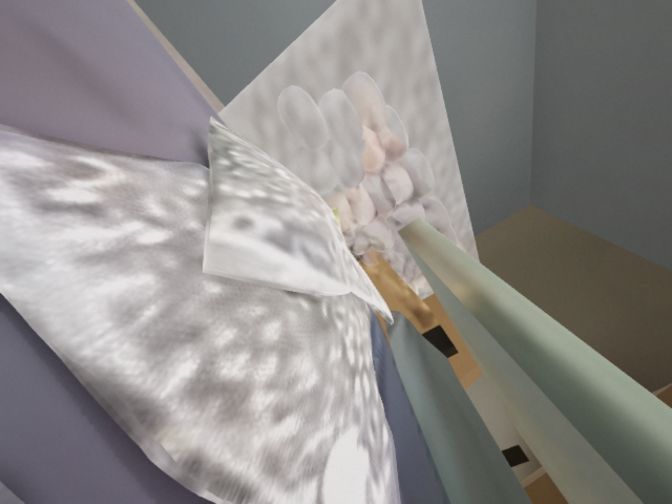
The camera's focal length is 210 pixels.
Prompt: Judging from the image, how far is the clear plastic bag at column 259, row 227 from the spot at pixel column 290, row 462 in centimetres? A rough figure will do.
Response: 10 centimetres

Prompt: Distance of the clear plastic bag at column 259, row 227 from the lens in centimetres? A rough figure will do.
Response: 10 centimetres

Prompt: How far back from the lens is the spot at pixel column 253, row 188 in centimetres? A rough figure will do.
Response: 13 centimetres

